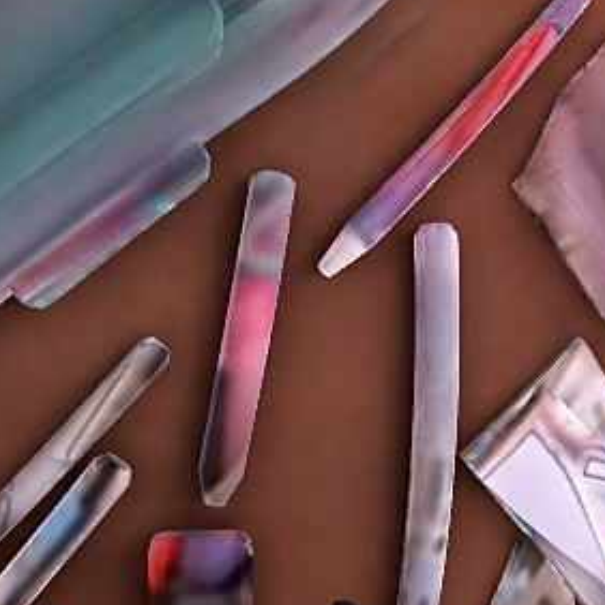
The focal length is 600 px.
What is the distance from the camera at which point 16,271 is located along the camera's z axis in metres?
0.115

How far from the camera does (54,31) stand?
0.182 ft

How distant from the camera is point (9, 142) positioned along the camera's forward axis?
0.206 ft

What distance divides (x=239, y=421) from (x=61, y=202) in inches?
2.53

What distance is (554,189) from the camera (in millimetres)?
153

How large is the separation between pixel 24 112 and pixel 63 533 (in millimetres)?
103

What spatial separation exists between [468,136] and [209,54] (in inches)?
3.96

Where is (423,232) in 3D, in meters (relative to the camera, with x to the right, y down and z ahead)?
(0.031, -0.017, 0.148)

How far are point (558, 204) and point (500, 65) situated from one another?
4.3cm

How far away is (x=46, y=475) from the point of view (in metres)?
0.128

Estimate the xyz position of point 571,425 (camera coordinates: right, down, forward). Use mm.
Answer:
(75, 35, 153)

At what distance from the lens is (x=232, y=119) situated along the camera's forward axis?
136 millimetres

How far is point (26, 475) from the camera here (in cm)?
12.8

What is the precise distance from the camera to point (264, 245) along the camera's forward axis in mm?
138
